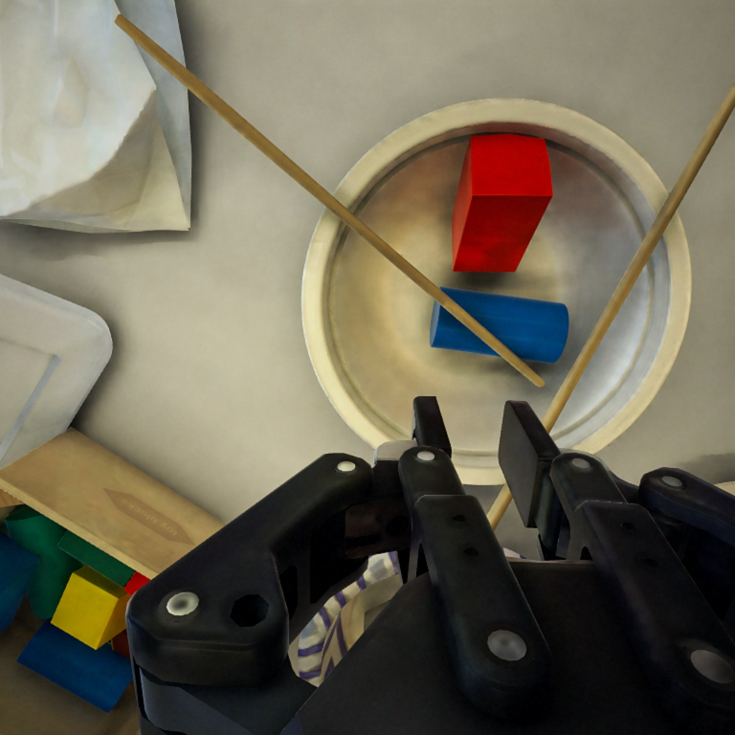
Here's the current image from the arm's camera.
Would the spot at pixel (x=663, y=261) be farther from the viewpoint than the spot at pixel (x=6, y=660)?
nope
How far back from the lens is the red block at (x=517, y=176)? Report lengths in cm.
19.7 centimeters
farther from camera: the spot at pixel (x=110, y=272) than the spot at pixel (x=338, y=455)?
yep
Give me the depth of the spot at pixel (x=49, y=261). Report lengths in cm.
27.5 centimeters
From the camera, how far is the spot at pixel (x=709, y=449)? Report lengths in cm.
29.0 centimeters
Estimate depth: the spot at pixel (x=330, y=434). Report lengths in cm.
29.3 centimeters
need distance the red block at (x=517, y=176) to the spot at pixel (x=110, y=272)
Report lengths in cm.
20.4 centimeters
